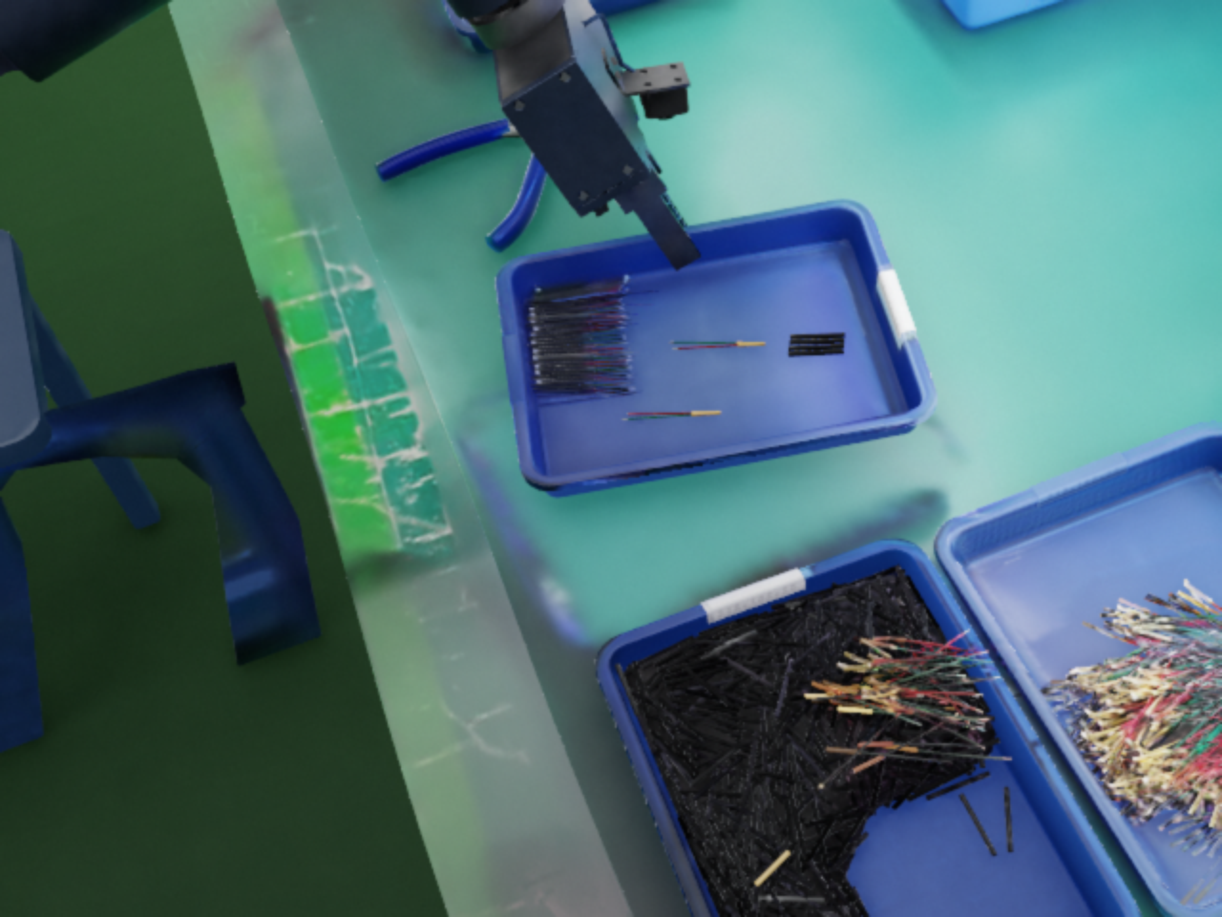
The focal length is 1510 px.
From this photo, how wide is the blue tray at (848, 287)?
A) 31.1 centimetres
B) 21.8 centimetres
B
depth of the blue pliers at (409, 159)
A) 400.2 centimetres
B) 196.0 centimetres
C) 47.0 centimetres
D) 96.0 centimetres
D
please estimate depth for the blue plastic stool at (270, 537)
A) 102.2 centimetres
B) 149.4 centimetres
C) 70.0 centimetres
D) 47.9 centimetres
B
